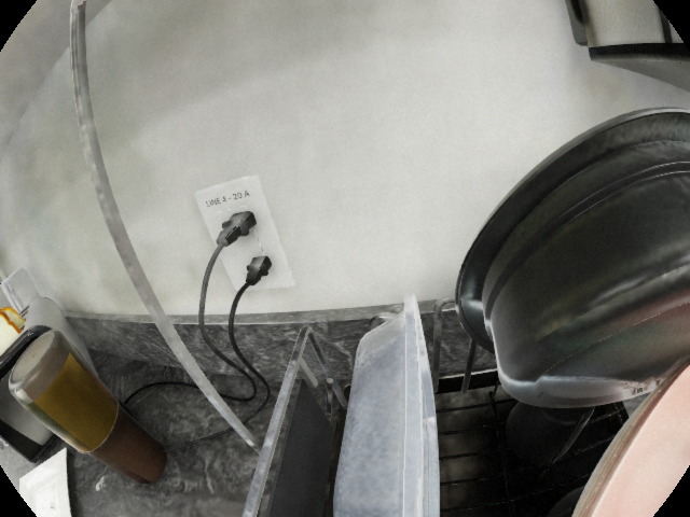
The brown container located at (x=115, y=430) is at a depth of 177 mm.
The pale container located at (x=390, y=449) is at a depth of 82 mm.
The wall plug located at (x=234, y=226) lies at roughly 211 mm from the camera.
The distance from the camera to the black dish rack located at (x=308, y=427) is 154 mm.
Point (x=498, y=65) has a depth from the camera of 148 mm.
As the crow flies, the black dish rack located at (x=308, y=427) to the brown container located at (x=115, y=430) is 226 mm.
